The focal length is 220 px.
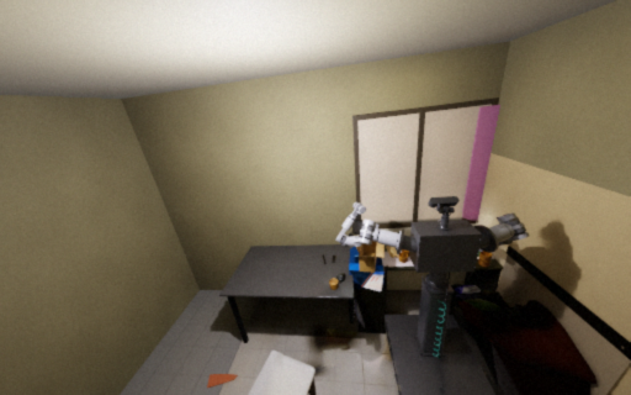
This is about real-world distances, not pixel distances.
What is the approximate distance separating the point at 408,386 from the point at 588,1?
227.1 cm

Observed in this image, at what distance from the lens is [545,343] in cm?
134.9

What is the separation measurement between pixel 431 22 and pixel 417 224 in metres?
1.04

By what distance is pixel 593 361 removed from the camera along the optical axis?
1.20 meters

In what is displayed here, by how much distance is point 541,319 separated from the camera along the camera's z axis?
1492 mm

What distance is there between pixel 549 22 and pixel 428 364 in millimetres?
2287

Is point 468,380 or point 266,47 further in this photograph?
point 468,380

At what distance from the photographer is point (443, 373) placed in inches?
57.91

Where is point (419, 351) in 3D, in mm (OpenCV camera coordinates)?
(777, 1146, 1611)

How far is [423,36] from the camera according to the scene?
4.008ft

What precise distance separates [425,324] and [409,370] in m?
0.35

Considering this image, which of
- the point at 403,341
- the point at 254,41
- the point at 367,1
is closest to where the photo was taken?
the point at 367,1

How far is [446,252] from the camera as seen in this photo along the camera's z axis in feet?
4.06

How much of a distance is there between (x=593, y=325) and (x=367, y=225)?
1317mm

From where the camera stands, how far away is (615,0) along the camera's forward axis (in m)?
1.01

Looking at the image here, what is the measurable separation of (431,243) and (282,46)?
4.341 feet

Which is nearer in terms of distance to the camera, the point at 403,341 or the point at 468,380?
the point at 468,380

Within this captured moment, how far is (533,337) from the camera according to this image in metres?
1.39

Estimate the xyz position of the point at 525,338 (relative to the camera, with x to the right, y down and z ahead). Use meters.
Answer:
(1.368, 0.919, 1.405)

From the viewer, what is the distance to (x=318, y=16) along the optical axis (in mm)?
790

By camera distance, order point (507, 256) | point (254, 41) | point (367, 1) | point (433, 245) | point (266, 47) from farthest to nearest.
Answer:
point (507, 256) > point (433, 245) > point (266, 47) > point (254, 41) > point (367, 1)

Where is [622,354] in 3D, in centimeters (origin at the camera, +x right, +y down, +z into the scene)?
(152.0, 77.7, 106.6)

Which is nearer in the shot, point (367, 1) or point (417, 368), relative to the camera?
point (367, 1)
